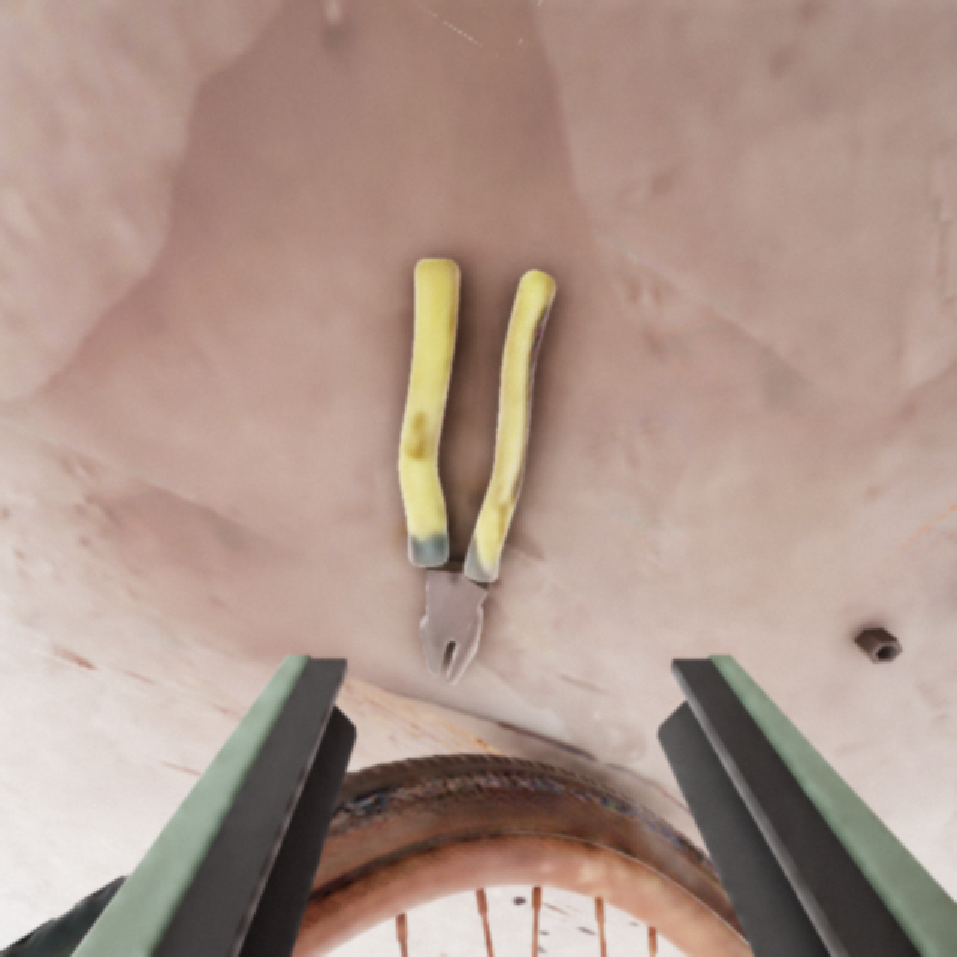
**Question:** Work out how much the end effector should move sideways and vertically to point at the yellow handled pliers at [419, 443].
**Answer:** Left 29mm, up 31mm.

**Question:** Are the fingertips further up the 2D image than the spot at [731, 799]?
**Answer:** Yes.

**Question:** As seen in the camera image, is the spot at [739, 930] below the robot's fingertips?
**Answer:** Yes.

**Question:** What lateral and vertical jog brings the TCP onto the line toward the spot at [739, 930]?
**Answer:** Right 140mm, down 243mm.

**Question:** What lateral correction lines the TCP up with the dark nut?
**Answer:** Right 196mm.

